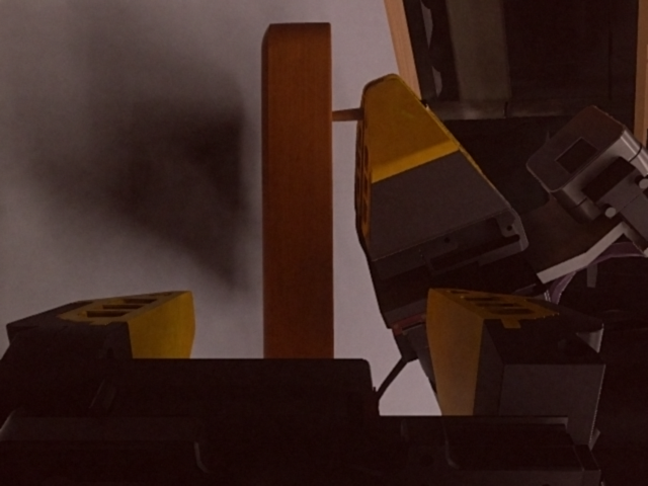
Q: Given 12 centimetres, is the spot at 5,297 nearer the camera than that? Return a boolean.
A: False
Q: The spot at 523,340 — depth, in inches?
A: About 6 inches.
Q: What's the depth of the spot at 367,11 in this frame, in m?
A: About 0.52 metres.
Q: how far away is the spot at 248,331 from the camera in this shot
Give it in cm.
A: About 40 centimetres.
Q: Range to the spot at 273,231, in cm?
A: About 21 centimetres.
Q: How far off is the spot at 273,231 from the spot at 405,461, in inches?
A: About 4 inches.
